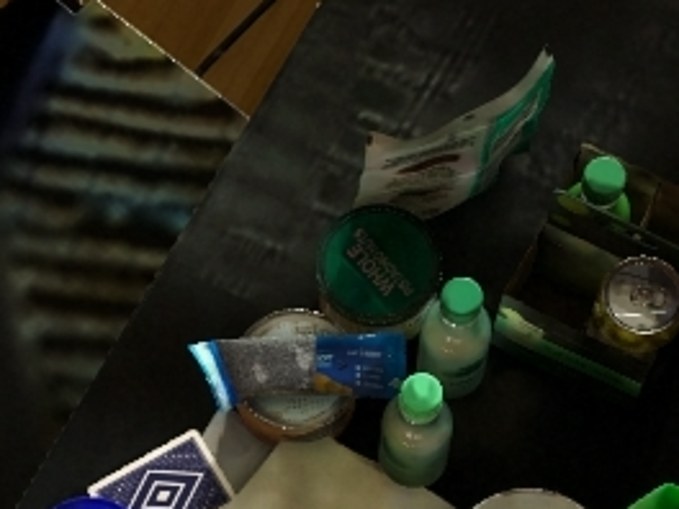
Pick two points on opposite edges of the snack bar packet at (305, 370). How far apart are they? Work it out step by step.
True span ~ 13.7 cm
Opposite edges: (205, 376), (406, 365)
Span in pixels = sqrt((406 - 205)**2 + (376 - 365)**2) = 201 px
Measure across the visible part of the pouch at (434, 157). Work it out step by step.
True span ~ 14.1 cm
Opposite edges: (358, 195), (544, 103)
Span in pixels = sqrt((544 - 358)**2 + (195 - 103)**2) = 208 px
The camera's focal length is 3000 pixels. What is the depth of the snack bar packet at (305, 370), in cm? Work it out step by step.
Depth = focal length * true span / span in pixels = 3000 * 13.7 / 201 = 204.5 cm
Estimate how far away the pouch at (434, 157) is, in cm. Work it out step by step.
Depth = focal length * true span / span in pixels = 3000 * 14.1 / 208 = 203.4 cm
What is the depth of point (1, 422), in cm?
244.2
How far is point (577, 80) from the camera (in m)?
2.165
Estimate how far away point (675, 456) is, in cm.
207.5
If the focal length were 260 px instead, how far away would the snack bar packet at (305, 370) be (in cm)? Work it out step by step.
Depth = focal length * true span / span in pixels = 260 * 13.7 / 201 = 17.7 cm
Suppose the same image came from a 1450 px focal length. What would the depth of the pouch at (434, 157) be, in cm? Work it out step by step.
Depth = focal length * true span / span in pixels = 1450 * 14.1 / 208 = 98.3 cm
